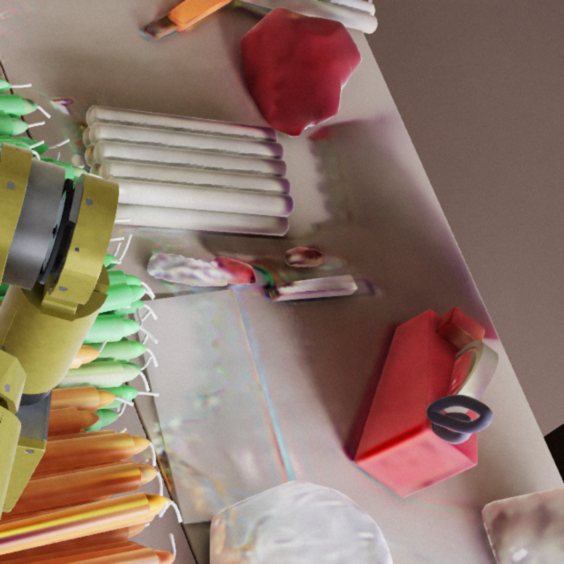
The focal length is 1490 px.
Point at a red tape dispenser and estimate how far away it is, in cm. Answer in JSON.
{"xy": [390, 450], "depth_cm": 148.4}
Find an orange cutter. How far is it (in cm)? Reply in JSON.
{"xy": [200, 7], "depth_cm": 172.4}
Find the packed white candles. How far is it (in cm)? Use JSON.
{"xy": [153, 179], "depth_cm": 150.0}
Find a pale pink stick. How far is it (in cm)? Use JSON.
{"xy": [334, 289], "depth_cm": 160.0}
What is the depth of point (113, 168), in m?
1.472
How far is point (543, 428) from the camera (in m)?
2.863
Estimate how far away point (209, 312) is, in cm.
149.7
